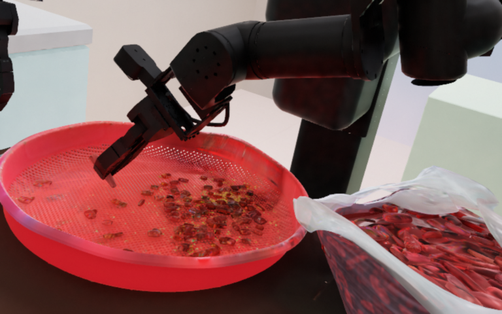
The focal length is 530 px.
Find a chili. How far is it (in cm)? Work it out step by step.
Pixel: (394, 216)
Edge pixels: (383, 218), (411, 218)
Span in pixels = 411 - 383 = 28 px
Physical span: about 4.3 cm
Depth = focal length * physical span / span in pixels = 530 * 4.3 / 28 = 81.4 cm
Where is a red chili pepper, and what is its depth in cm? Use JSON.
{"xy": [415, 246], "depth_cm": 69.2}
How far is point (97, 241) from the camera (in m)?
0.787
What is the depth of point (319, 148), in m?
1.232
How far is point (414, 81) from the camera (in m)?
0.652
